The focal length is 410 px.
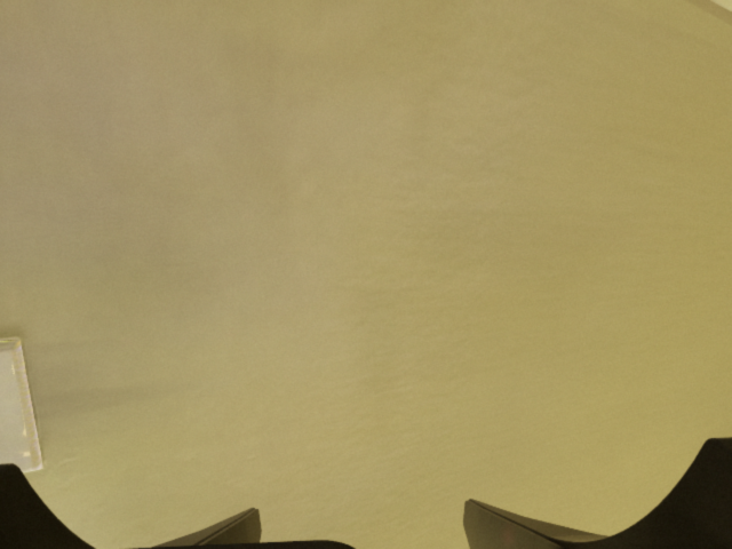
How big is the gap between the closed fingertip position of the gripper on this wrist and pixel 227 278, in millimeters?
148

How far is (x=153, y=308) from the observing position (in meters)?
0.23

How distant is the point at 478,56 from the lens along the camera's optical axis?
25.8 cm

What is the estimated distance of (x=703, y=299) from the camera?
51.0 centimetres

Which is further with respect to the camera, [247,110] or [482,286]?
[482,286]

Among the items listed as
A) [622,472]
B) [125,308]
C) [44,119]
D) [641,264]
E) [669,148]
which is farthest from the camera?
[622,472]

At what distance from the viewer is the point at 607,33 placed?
0.30 m

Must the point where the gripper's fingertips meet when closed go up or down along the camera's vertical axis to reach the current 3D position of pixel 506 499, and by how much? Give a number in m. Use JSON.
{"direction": "down", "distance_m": 0.173}

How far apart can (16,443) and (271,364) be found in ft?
0.45

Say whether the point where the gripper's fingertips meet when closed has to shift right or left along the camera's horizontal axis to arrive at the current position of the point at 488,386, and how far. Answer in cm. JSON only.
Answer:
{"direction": "right", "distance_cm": 11.5}

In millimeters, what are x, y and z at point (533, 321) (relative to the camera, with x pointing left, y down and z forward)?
(-154, 44, 376)

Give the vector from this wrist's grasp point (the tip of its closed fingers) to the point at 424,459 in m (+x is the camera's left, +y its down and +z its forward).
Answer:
(-0.055, 0.086, 0.233)

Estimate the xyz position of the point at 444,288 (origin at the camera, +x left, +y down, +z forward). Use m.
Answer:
(-0.060, 0.011, 0.313)

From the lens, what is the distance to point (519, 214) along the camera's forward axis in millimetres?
321

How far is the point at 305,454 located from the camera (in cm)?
31.0

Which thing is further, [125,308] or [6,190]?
[125,308]

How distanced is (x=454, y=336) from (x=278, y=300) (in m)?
0.15

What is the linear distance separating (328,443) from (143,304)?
0.17 metres

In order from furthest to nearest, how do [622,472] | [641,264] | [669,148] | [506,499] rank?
[622,472]
[506,499]
[641,264]
[669,148]

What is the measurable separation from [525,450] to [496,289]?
0.724ft

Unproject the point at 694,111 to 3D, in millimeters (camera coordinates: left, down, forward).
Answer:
(-300, -149, 373)

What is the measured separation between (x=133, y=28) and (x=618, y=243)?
0.41m

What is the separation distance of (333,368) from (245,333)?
7.2cm

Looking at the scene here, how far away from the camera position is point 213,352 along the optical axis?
0.816 feet

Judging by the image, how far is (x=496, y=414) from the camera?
0.40 metres

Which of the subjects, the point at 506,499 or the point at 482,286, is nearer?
the point at 482,286

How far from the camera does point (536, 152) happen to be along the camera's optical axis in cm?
30.6
